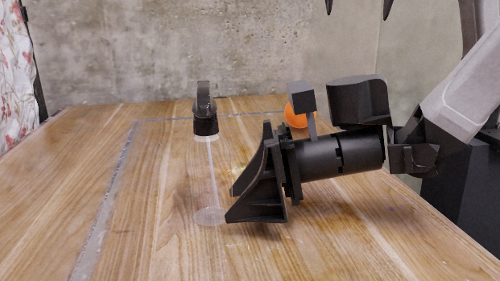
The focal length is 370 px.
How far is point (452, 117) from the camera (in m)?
0.40
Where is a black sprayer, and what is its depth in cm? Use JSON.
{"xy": [202, 121], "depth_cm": 45.4}
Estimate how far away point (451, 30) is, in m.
1.25
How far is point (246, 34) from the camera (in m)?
1.17
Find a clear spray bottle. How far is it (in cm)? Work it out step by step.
Pixel: (208, 197)
Endpoints: (206, 136), (211, 226)
Apparent span = √((211 − 206)² + (226 − 136)²) = 90 px
Physical span ≈ 12.0 cm
Distance from the camera = focal length × physical span ÷ apparent span = 370 × 12.0 ÷ 90 = 49.3 cm
